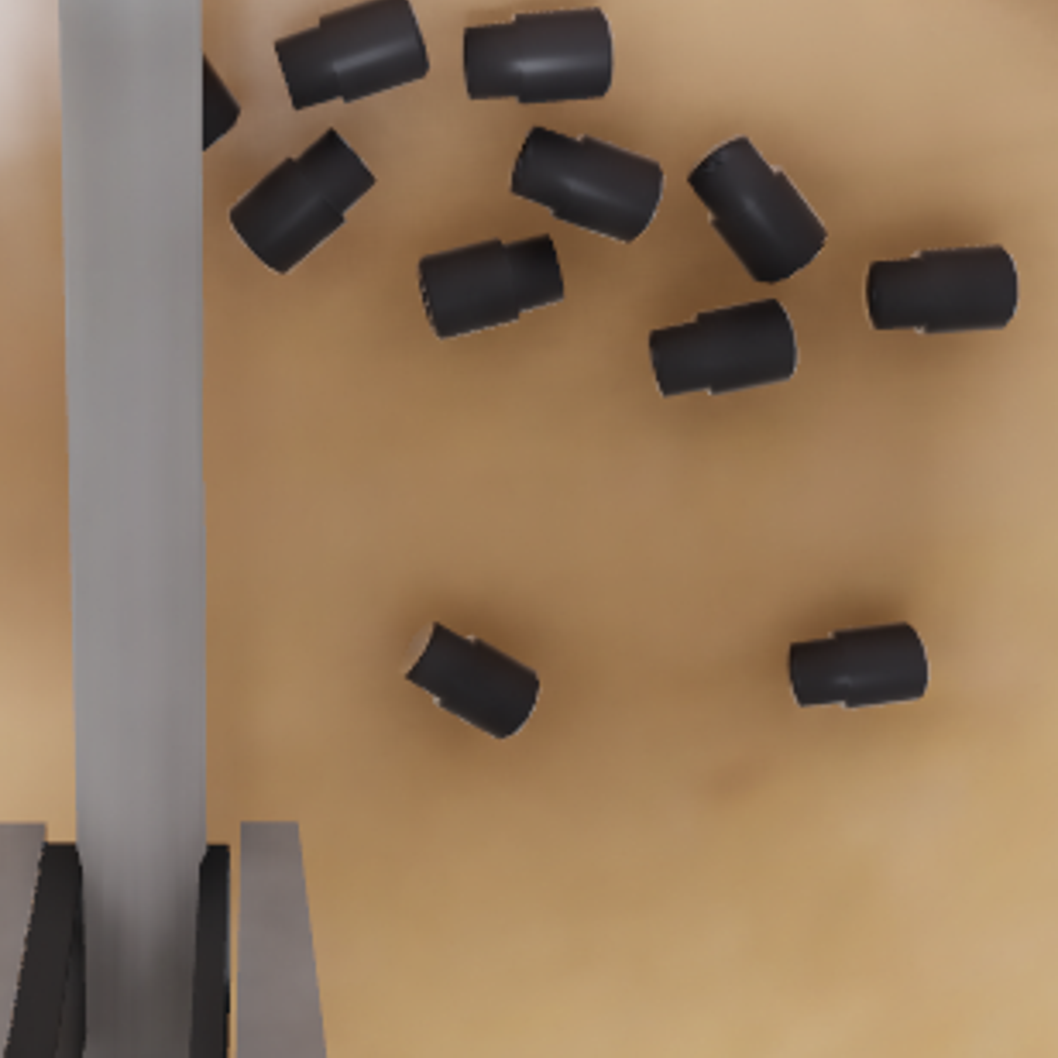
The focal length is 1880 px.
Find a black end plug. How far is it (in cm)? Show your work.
Pixel: (451, 293)
Edge pixels: (422, 300), (559, 266)
Apparent size = √((559 − 422)² + (300 − 266)²) = 141 px
Physical size ≈ 1.3 cm
Distance = focal length × physical size / apparent size = 1880 × 1.3 / 141 = 17.3 cm
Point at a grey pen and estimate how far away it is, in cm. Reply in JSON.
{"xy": [152, 163], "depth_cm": 11.8}
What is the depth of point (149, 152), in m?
0.12
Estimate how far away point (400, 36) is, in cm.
16.2
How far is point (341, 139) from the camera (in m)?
0.17
